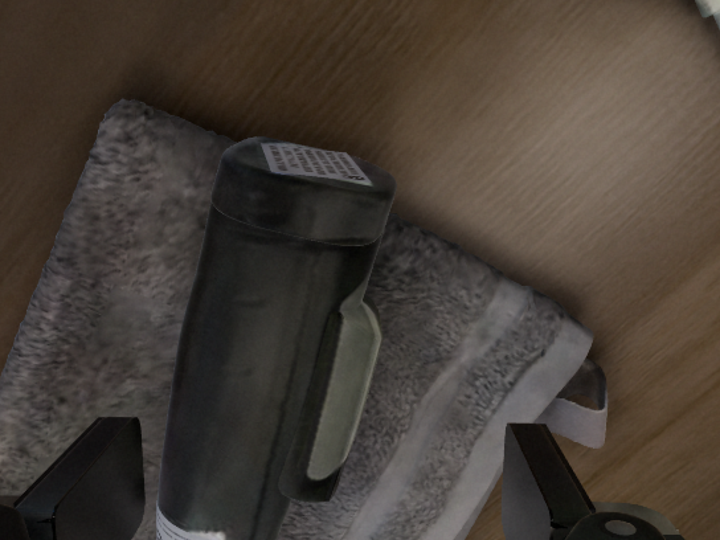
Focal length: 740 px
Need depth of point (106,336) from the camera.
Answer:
0.247 m.
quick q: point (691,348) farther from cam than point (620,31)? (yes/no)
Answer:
Yes.
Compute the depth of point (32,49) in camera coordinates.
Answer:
0.240 m.
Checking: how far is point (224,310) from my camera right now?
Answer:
0.204 m.
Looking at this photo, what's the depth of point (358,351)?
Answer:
0.210 m.
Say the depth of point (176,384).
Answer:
0.219 m.
